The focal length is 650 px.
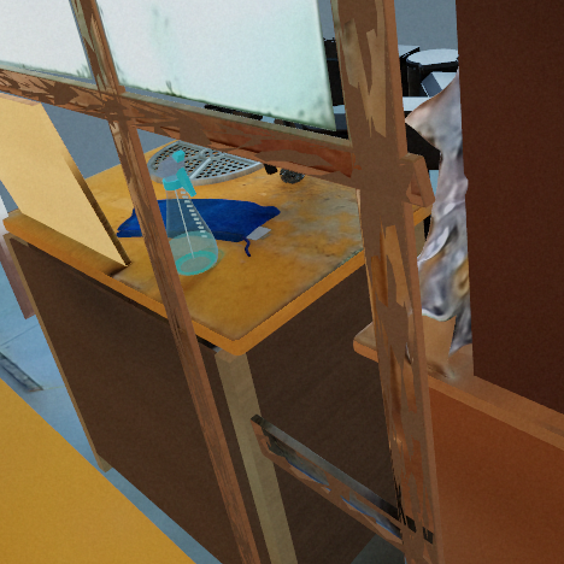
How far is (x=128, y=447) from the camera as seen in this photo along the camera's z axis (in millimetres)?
1422

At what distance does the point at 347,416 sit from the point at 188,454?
281 millimetres

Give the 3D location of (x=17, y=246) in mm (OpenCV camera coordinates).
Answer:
(-512, -73, 1312)

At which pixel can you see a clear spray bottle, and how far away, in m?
(182, 213), 0.985 m

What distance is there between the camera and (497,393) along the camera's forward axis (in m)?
0.611

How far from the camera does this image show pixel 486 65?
0.456 m

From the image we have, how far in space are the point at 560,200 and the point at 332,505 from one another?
2.734ft

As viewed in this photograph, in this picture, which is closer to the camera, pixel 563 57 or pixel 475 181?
pixel 563 57

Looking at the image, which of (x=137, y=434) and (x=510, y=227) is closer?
(x=510, y=227)

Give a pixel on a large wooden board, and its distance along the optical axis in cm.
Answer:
[6,130], 106.4 cm

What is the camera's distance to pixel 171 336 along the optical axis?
974mm

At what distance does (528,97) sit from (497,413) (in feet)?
0.975

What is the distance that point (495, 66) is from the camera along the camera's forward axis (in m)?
0.451

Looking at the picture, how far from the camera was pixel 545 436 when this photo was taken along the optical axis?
571 mm

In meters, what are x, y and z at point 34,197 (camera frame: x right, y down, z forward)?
(-0.447, -0.157, 1.209)

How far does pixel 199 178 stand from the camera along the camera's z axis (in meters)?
1.324

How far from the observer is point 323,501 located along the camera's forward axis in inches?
45.06

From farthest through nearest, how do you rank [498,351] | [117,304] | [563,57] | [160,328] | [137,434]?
[137,434] → [117,304] → [160,328] → [498,351] → [563,57]

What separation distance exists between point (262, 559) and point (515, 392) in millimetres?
699
